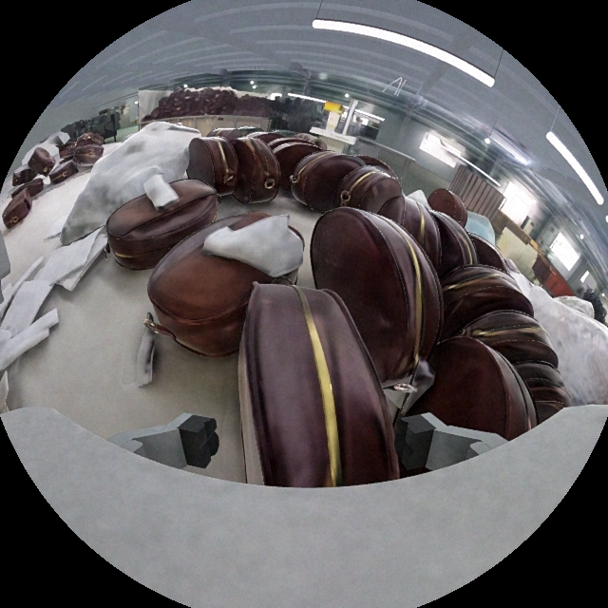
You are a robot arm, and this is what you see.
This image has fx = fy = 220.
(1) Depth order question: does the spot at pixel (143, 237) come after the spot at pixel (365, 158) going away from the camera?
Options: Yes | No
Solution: No
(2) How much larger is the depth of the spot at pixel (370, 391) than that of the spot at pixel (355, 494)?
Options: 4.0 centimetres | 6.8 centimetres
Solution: 6.8 centimetres
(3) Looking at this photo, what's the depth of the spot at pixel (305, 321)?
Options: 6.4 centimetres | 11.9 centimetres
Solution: 11.9 centimetres
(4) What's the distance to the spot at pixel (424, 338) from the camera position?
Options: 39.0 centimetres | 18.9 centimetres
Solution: 18.9 centimetres
